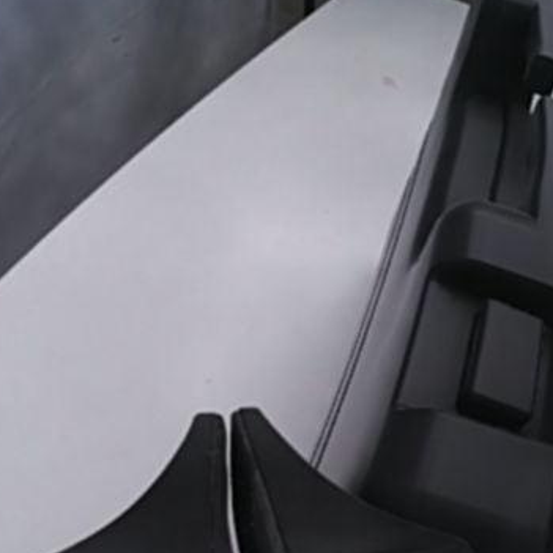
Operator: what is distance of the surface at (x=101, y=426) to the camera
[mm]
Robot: 320 mm.
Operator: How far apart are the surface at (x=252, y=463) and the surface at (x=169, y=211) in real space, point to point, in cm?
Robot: 35.1 cm.
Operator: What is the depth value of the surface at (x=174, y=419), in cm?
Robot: 32.8 cm.
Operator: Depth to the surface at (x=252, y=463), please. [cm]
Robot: 8.8 cm.
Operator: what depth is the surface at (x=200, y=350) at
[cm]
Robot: 35.7 cm.
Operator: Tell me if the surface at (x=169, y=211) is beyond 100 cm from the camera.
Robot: No.
